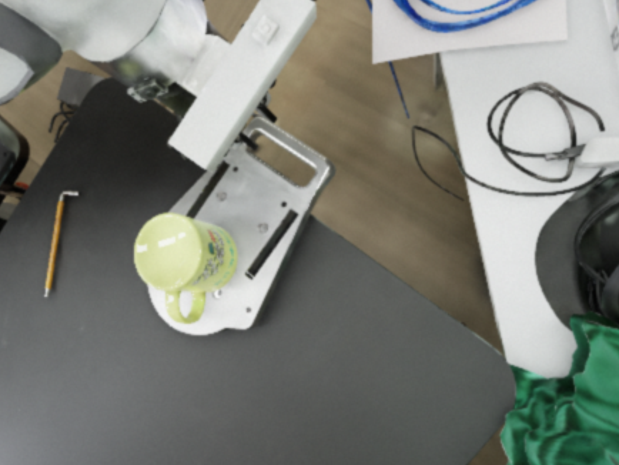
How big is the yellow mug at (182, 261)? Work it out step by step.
Real span: about 11.5 cm
Endpoints: (141, 229), (217, 289)
Apparent span = sqrt((217 - 141)^2 + (289 - 229)^2) = 97 px
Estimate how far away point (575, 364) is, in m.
0.46
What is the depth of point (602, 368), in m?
0.40
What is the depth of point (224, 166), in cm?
61.4
